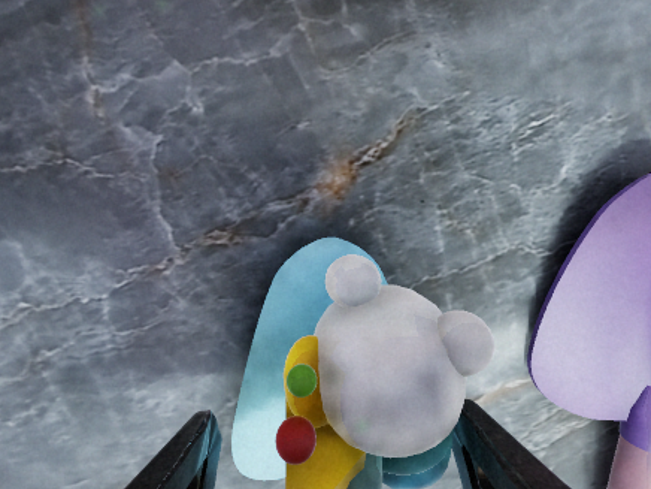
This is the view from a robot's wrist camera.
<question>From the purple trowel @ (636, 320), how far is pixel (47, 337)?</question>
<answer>0.212 meters</answer>
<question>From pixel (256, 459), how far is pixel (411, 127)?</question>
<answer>0.128 meters</answer>
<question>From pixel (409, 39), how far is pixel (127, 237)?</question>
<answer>0.118 meters</answer>
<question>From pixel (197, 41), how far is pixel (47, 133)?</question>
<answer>0.060 meters</answer>
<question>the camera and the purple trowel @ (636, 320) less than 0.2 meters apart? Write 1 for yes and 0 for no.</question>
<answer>1</answer>
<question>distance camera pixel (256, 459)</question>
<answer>0.106 meters</answer>
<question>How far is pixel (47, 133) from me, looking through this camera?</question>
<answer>0.099 meters</answer>
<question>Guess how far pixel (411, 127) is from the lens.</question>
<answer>0.102 meters</answer>
